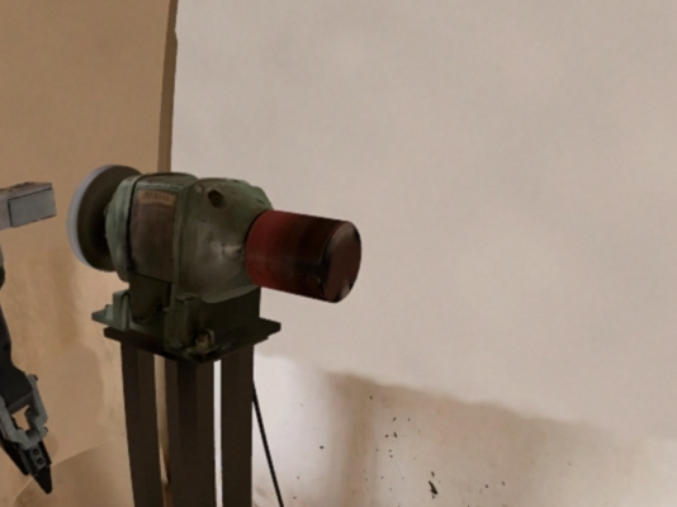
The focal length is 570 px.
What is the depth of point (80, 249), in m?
0.63
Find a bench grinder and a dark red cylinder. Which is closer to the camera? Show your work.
Bench grinder: pixel (211, 298), depth ≈ 56.9 cm
Dark red cylinder: pixel (321, 261), depth ≈ 50.1 cm
Depths: 50.1 < 56.9
Closer to the camera: dark red cylinder
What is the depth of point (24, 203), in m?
0.37
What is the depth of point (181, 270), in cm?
55.7
